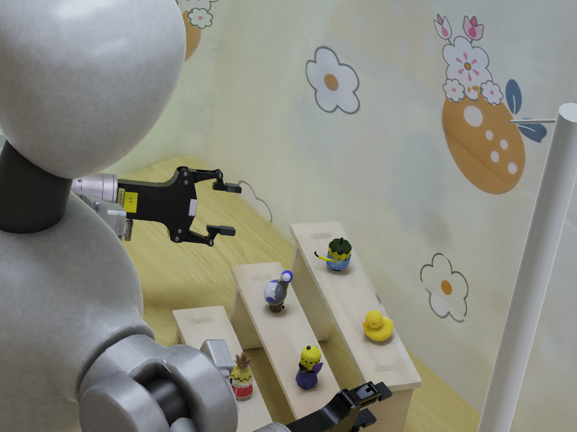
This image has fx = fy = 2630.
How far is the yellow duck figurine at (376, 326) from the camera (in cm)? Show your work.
True span ~ 3.7 cm
Opposite edges: (365, 318), (390, 336)
Apparent span = sqrt((390 - 365)**2 + (336 - 318)**2) = 31 px
Distance from the camera = focal length * true span / apparent span = 2630 * 3.7 / 31 = 313.9 cm
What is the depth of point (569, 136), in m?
1.690
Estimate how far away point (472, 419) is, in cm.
317.7
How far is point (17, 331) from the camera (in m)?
2.469
